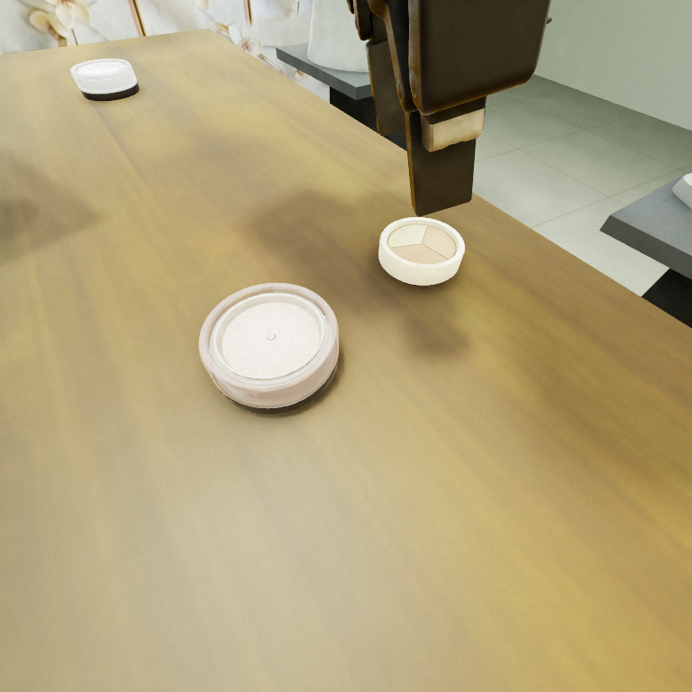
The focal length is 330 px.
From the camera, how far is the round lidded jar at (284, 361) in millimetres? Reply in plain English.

It's 138mm away.

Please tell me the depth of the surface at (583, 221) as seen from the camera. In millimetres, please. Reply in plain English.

Its depth is about 1528mm.

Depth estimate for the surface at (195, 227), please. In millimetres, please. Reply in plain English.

223mm or so.

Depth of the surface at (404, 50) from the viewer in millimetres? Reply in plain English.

That's 90mm.

